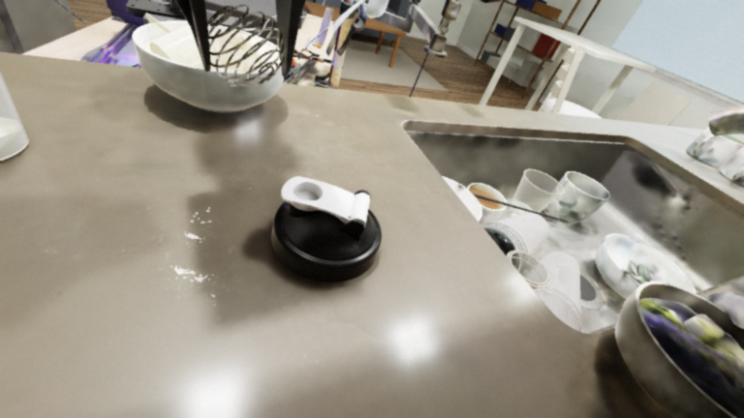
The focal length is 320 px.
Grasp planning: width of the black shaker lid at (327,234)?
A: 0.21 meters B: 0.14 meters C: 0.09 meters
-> C
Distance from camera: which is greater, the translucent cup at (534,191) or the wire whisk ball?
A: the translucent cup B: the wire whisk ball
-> A
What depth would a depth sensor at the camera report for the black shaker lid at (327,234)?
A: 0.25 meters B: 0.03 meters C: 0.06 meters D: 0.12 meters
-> A
